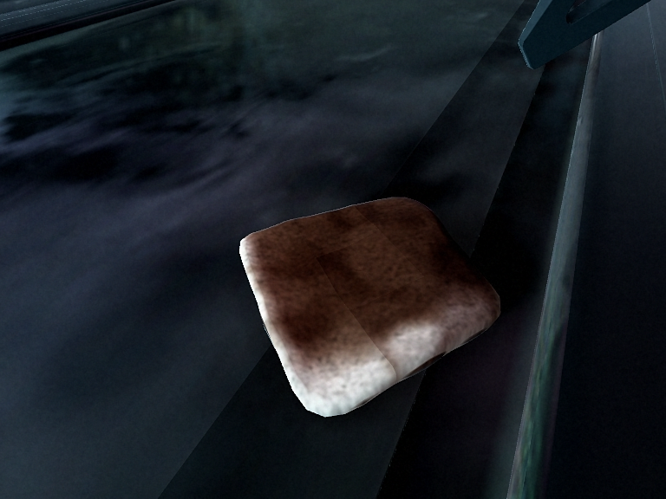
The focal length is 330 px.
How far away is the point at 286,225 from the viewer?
157 millimetres

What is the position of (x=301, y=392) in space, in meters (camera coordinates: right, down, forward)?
(-0.010, 0.046, 0.105)

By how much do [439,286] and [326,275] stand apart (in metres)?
0.045

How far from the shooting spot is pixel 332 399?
102 millimetres

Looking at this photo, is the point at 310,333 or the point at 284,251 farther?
the point at 284,251

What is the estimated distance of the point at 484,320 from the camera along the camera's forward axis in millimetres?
120

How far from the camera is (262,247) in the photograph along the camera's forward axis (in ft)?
0.484

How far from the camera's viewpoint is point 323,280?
0.136 meters

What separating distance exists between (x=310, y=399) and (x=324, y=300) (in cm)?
3.8

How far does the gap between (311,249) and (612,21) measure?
0.459 ft

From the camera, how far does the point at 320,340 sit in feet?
0.388

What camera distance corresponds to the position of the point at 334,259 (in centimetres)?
14.3

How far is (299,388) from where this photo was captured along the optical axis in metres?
0.106

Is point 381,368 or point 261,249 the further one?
point 261,249

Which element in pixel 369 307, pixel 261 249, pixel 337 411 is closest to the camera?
pixel 337 411

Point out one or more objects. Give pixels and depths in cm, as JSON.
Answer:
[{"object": "brown cream slab", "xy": [383, 306], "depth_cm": 12.3}]

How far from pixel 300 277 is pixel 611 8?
14.7 centimetres

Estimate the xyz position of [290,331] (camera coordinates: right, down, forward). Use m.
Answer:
(-0.015, 0.029, 0.118)
